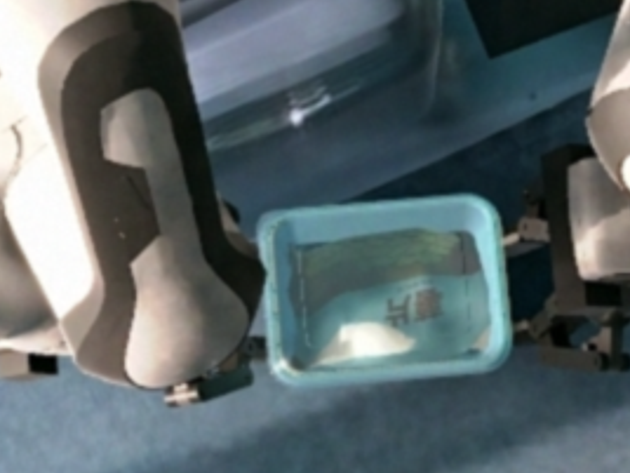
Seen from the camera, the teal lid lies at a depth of 120.0 centimetres.
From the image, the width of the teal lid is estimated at 14.7 centimetres.
